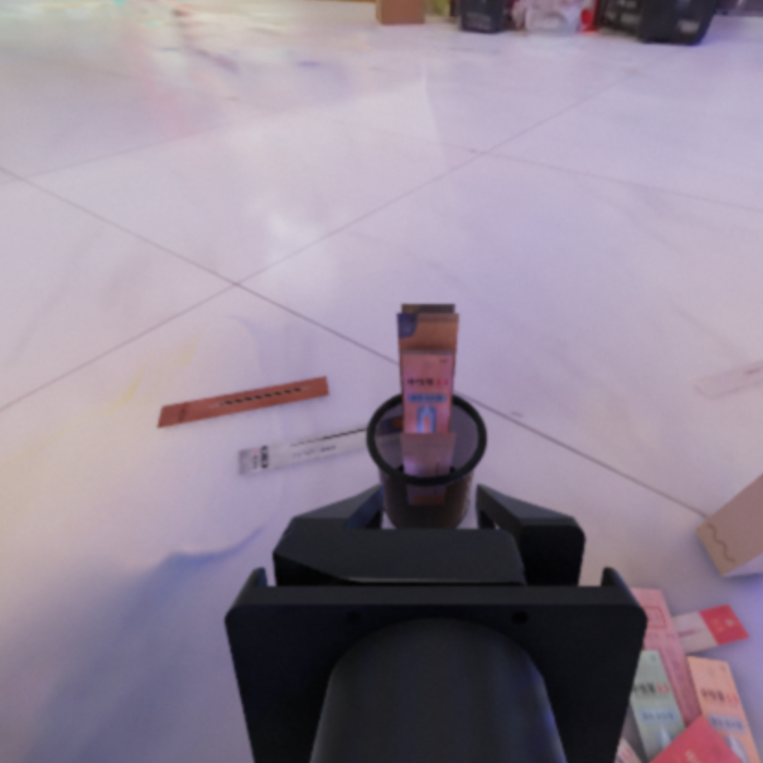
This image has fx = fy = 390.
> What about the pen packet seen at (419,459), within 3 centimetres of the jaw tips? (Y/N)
N.
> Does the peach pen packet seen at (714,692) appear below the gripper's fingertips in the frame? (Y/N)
Y.
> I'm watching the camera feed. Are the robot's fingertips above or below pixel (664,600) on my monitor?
Above.
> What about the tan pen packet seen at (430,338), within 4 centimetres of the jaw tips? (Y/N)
N.
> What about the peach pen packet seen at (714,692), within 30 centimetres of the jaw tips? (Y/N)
Y.
